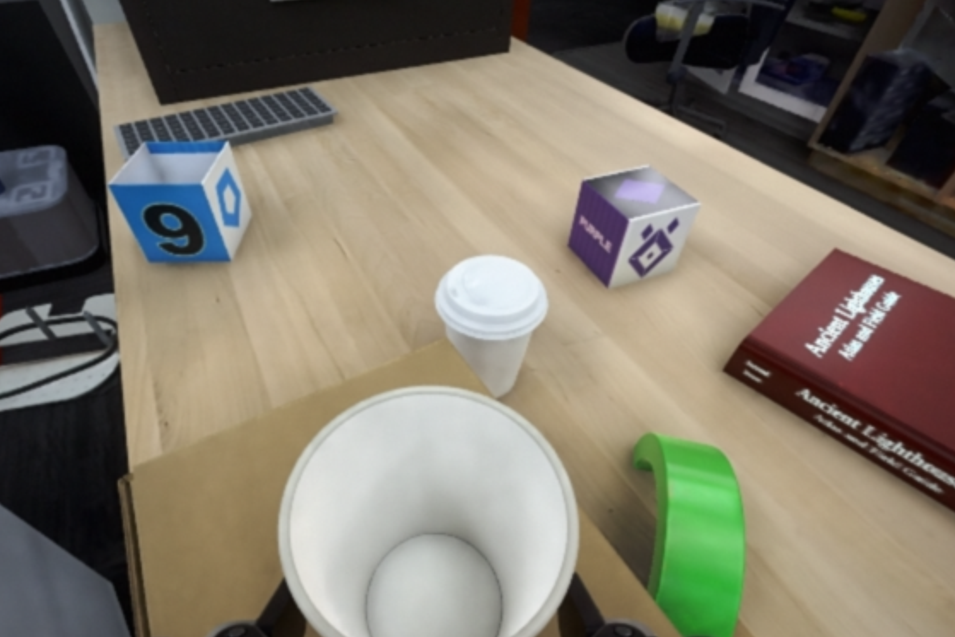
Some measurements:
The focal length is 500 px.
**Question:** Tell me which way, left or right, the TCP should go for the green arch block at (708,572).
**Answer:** right

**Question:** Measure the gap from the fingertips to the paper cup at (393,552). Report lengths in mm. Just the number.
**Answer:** 56

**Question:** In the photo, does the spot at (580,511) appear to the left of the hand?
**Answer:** no

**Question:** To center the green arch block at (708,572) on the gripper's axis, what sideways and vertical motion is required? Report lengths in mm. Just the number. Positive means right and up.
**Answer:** (143, -30)

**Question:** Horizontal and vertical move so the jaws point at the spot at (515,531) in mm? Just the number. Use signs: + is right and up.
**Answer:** (32, 14)

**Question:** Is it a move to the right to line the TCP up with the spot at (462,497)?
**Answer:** yes

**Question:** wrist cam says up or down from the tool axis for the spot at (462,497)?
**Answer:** up

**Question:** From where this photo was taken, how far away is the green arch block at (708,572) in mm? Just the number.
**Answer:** 263

